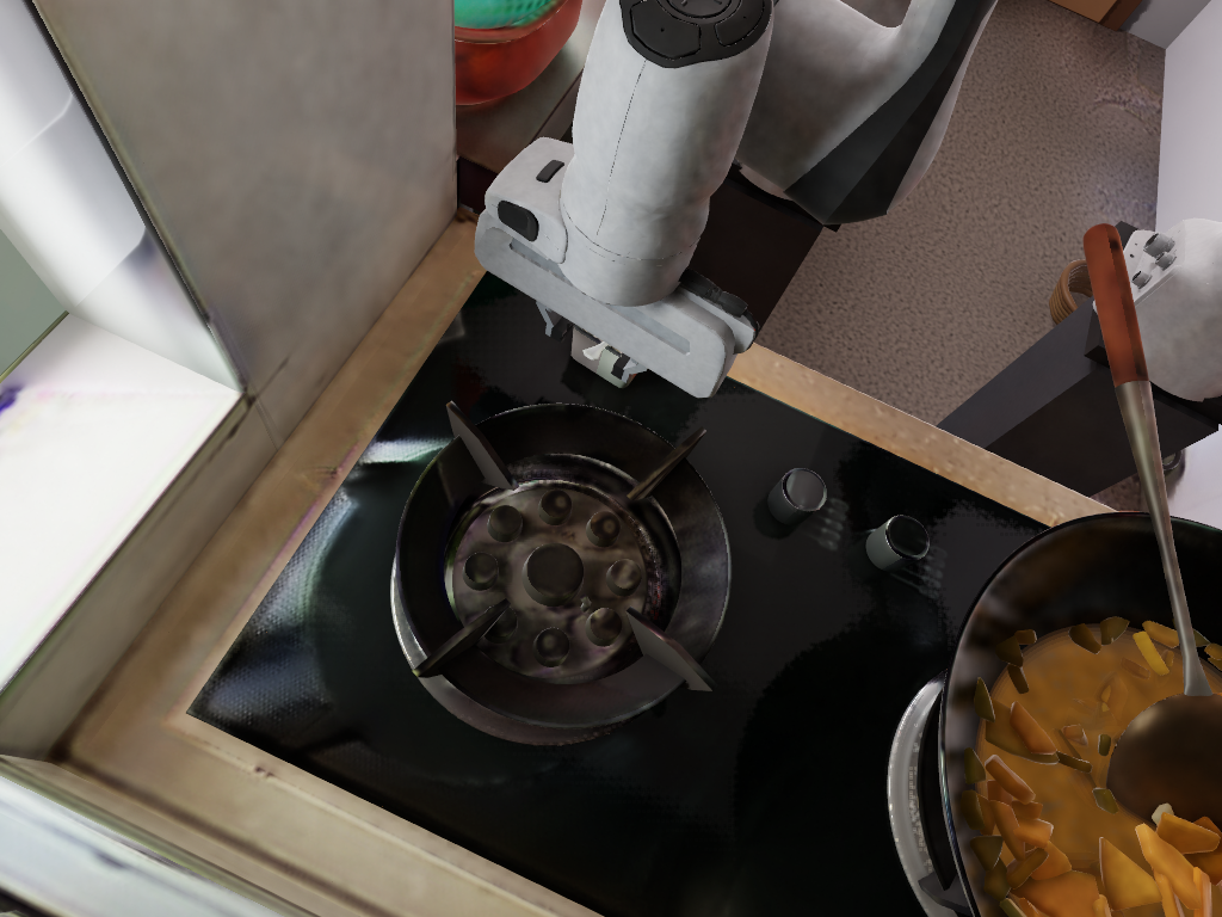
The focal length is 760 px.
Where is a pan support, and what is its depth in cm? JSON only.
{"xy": [567, 424], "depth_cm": 59.0}
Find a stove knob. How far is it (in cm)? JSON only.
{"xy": [889, 545], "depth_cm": 60.0}
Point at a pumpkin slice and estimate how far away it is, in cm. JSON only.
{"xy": [1023, 719], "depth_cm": 47.1}
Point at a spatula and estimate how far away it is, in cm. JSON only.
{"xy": [1178, 730], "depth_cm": 45.0}
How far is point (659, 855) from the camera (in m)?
0.506
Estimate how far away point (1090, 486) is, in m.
0.931
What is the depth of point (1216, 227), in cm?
75.6
